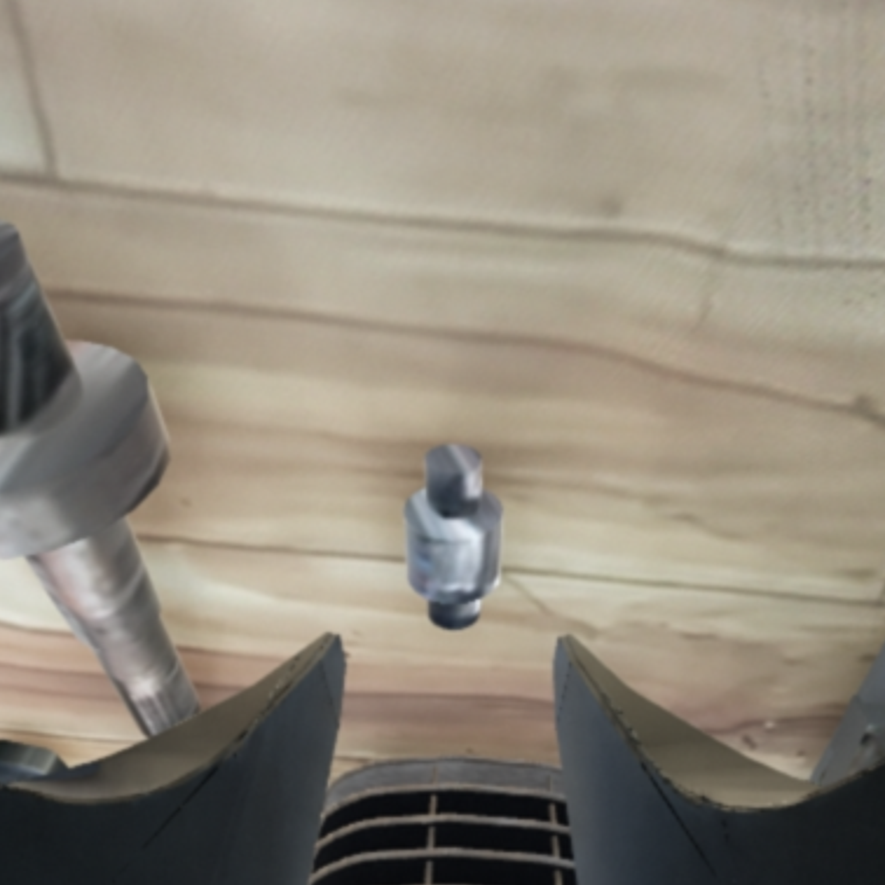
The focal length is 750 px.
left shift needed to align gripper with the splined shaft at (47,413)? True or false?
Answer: true
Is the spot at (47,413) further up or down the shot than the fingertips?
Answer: up
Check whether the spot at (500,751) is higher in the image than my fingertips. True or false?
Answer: false
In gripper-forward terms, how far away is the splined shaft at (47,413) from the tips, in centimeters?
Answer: 1.5 centimeters
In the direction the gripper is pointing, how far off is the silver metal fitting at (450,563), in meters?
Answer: 0.018 meters
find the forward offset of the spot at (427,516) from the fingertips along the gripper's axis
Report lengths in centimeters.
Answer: 2.6 centimeters
